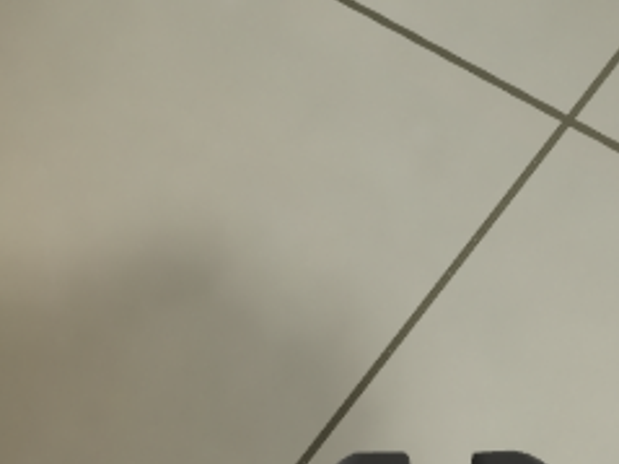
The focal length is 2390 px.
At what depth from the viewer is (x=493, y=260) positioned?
3.282ft

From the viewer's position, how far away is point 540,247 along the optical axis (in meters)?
0.998

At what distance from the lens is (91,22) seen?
1107 mm

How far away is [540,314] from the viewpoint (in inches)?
38.73

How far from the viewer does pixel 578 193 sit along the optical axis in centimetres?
100.6

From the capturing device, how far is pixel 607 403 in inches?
37.74

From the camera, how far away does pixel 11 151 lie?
108.4cm

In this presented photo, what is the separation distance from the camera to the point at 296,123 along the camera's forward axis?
1.055 metres

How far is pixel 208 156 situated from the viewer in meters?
1.058
